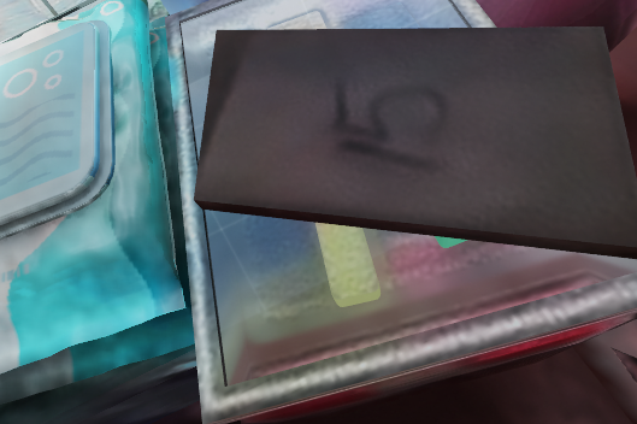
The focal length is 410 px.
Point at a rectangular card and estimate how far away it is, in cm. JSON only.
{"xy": [507, 102], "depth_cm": 10.2}
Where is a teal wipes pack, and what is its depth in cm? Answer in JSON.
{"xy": [66, 170], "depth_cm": 13.6}
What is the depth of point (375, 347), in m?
0.09
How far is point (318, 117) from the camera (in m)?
0.12
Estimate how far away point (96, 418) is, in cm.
17.0
